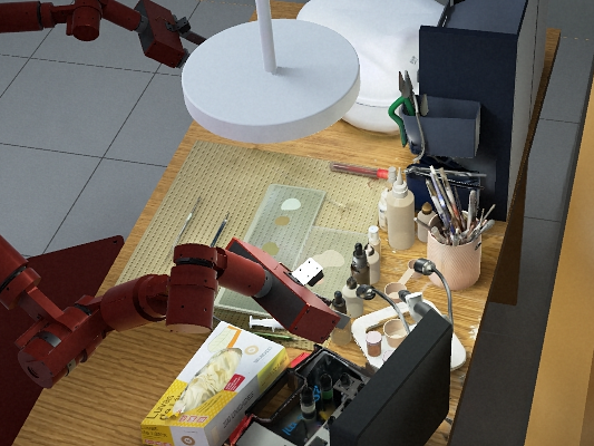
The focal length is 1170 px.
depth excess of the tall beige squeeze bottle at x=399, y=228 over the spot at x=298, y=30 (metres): 0.33
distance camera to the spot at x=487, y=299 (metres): 1.77
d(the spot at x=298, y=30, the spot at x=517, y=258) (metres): 1.29
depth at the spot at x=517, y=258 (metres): 2.64
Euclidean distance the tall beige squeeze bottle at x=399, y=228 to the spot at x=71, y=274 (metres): 0.99
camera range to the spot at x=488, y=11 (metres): 1.80
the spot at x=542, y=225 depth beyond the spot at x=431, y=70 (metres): 1.22
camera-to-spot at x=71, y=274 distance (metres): 2.55
